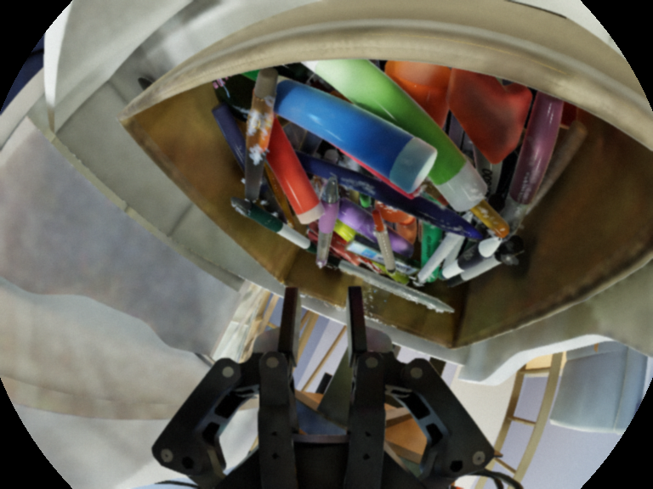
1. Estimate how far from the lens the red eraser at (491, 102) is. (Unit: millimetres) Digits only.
52
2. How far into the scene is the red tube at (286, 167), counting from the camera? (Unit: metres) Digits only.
0.122
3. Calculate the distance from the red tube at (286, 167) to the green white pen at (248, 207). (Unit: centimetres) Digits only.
5.4
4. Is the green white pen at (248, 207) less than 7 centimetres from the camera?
No.
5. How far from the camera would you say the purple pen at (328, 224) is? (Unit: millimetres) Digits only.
157
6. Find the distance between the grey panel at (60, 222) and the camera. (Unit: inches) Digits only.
3.9
